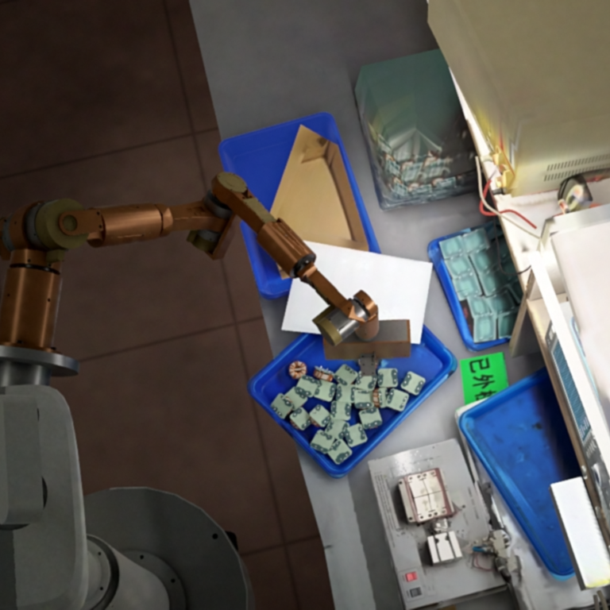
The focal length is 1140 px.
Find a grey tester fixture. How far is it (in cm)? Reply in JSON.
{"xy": [455, 534], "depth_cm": 199.3}
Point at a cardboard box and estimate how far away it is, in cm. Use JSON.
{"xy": [323, 206], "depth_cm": 226.1}
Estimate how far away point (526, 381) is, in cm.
207.2
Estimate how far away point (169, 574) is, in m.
2.434
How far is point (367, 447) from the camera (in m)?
2.094
